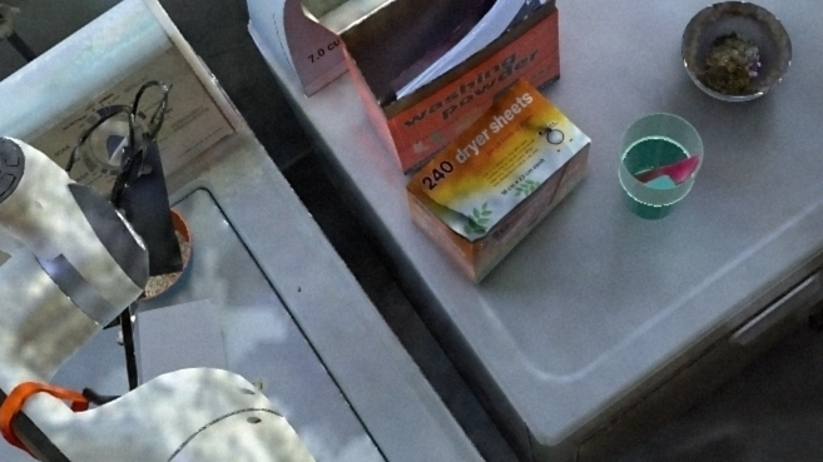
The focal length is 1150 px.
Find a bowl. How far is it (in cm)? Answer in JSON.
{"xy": [769, 36], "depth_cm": 135.1}
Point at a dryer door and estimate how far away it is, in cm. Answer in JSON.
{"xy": [603, 442], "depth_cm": 153.6}
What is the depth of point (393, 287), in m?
2.262
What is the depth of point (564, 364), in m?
1.264
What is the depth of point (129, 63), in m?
1.291
